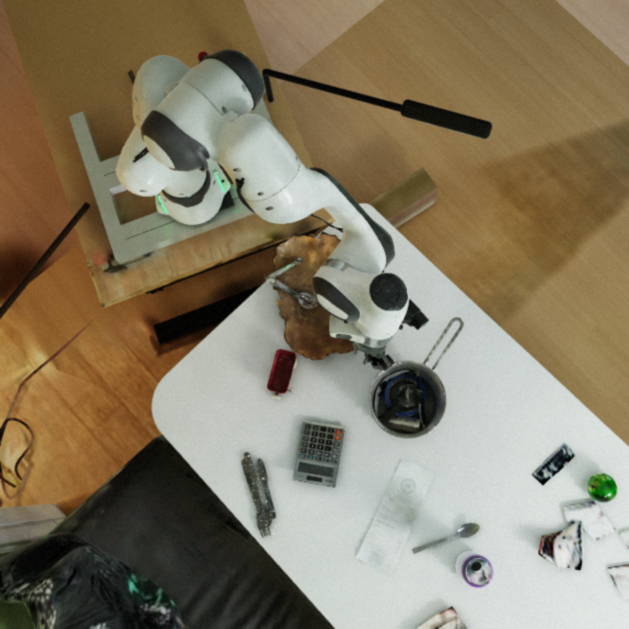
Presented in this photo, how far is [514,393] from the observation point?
1.73 m

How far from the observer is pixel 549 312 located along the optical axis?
2.52 m

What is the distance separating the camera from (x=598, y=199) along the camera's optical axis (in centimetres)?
260.2

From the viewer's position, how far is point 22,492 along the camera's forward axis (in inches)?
97.00

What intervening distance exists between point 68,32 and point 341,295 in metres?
1.22

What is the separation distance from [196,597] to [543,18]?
2334 mm

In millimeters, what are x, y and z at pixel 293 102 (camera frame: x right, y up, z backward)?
(-78, 782, -2748)

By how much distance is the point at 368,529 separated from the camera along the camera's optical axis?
1.68m

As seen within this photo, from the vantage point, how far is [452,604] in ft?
5.37

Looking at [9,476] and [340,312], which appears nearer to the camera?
[340,312]

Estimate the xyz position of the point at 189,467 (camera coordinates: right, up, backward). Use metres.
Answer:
(-0.328, -0.400, -1.949)

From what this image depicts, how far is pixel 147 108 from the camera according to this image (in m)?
1.23

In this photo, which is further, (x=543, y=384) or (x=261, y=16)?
(x=261, y=16)

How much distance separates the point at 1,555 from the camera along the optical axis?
1.97 meters

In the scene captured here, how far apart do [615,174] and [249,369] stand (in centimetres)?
160.5

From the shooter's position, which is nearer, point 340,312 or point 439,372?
point 340,312

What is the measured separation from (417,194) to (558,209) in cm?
52.4
